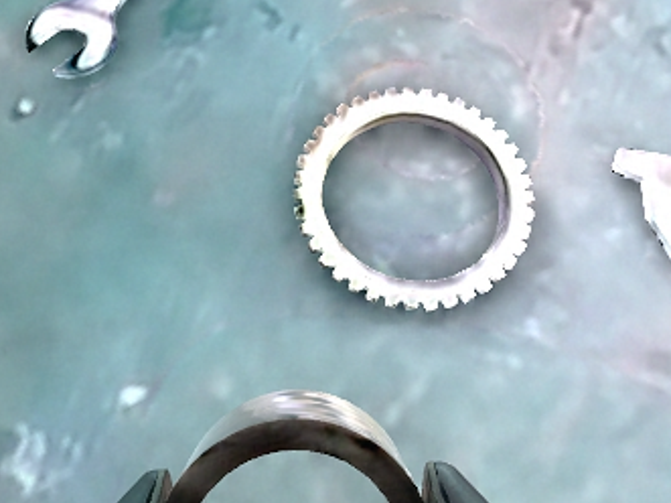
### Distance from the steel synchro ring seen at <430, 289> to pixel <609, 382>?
approximately 6.5 cm

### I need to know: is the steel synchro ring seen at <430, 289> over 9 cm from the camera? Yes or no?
yes

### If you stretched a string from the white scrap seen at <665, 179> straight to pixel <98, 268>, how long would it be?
approximately 19.7 cm

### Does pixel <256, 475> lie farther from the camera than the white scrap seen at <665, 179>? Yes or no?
no

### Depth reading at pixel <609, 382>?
approximately 20.5 cm

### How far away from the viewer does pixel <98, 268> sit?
approximately 20.7 cm

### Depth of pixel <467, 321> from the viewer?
approximately 20.9 cm

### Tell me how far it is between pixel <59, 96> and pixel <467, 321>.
approximately 16.2 cm

